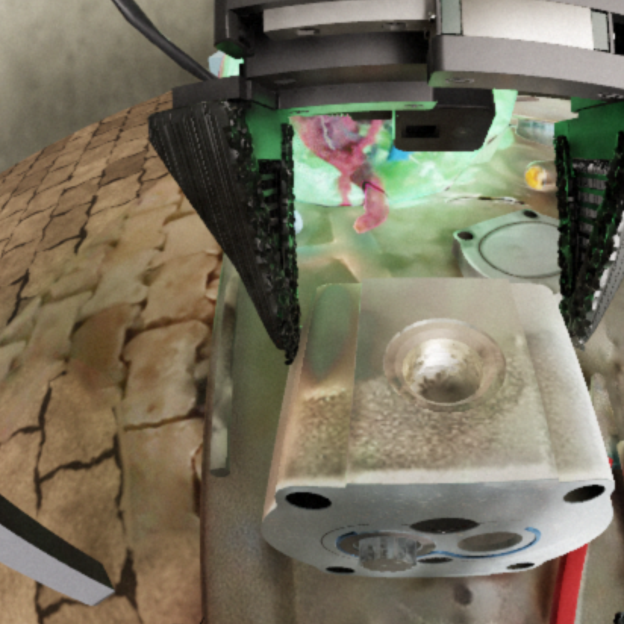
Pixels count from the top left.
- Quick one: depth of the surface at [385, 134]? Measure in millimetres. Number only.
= 281
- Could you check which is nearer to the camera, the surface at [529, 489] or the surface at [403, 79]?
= surface at [529, 489]
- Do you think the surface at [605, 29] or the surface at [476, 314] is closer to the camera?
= surface at [605, 29]
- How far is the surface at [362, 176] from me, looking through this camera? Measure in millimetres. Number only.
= 286
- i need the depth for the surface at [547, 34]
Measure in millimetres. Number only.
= 71
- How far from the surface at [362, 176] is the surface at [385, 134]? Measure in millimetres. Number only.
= 34
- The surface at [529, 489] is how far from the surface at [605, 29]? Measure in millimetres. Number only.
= 103
